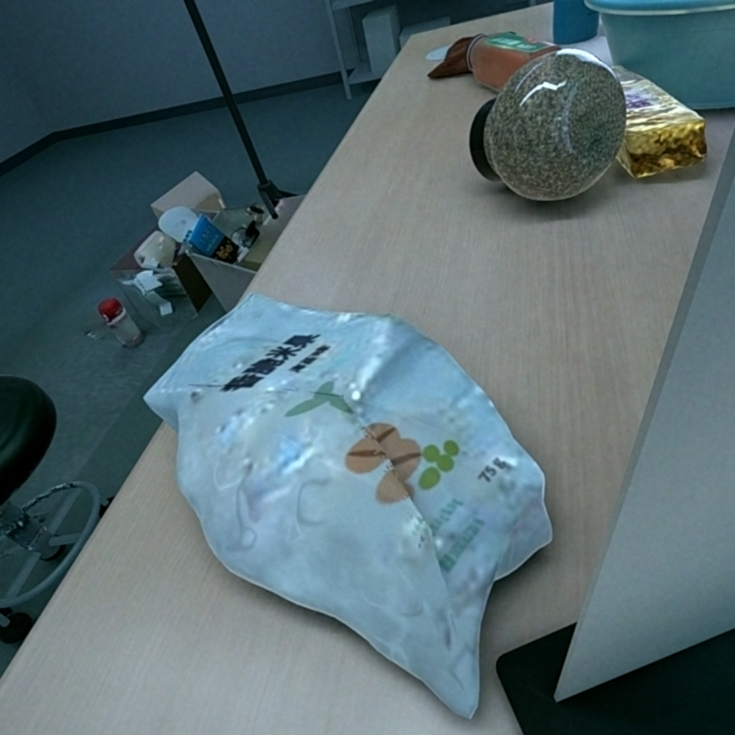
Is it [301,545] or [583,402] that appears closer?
[301,545]

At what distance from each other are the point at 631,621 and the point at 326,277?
0.265 m

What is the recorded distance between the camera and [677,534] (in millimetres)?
75

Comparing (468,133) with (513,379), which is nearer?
(513,379)

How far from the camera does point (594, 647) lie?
0.336ft

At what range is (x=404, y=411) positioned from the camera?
169 millimetres

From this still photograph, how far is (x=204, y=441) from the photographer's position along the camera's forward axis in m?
0.179

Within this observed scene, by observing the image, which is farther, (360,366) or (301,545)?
(360,366)

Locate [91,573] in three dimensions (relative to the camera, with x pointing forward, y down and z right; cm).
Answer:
(19.9, 8.4, -11.3)

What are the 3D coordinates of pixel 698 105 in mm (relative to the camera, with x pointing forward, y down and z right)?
(372, -200, 253)

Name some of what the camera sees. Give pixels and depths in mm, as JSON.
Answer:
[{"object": "stool", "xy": [36, 420], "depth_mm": 752}, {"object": "light stand", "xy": [266, 194], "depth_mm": 1538}, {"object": "bottle", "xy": [113, 315], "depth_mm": 1616}, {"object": "round clear jar", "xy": [549, 108], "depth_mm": 272}]

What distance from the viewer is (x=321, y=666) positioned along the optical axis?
0.509 feet

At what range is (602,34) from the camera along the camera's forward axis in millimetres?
583

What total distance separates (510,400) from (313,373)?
0.089m

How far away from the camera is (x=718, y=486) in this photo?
0.068m

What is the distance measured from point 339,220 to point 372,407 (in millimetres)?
247

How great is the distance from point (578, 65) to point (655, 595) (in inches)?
11.21

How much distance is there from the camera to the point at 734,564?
9.3 cm
